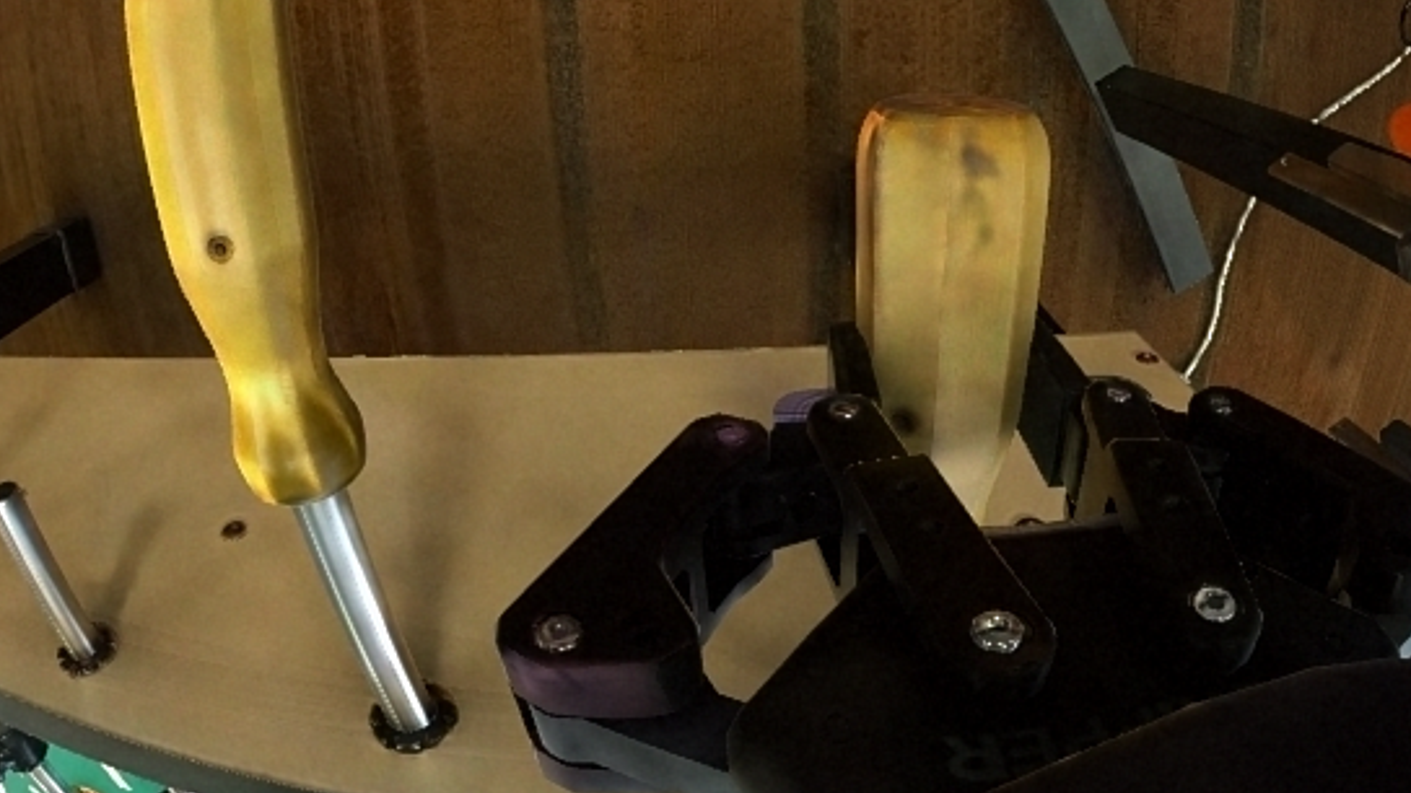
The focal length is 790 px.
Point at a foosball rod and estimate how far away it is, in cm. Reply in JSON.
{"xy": [958, 237], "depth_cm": 13.4}
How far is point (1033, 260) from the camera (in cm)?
14.4
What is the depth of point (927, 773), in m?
0.064
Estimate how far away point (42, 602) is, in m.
0.185
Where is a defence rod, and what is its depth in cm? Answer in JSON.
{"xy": [237, 206], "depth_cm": 13.1}
